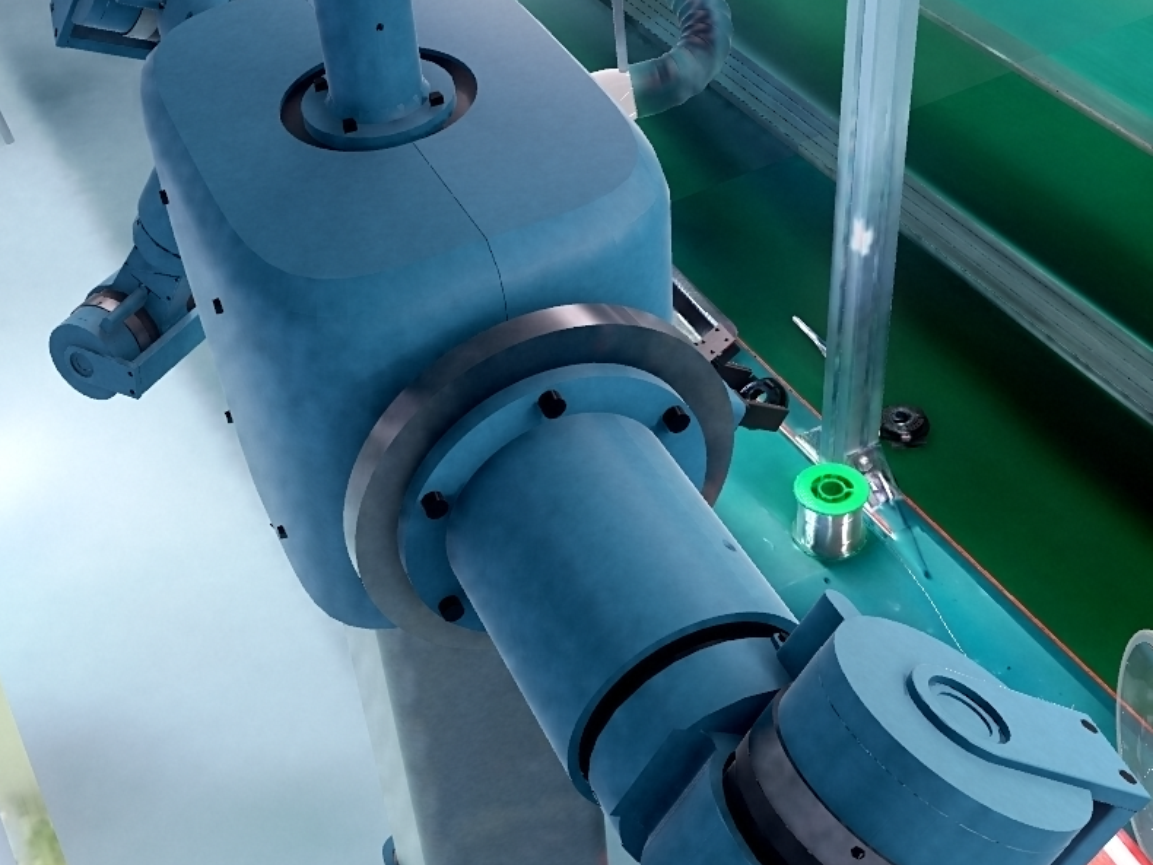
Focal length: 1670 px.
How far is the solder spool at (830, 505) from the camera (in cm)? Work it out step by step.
Real size ≈ 8.6 cm
Edges: (827, 559), (833, 464)
Size in the image = √((833 − 827)² + (559 − 464)²) = 95 px
Distance = focal length × real size ÷ size in the image = 1670 × 8.6 ÷ 95 = 151.2 cm
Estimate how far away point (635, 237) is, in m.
0.688
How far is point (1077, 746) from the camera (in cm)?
53.5
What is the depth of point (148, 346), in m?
1.386
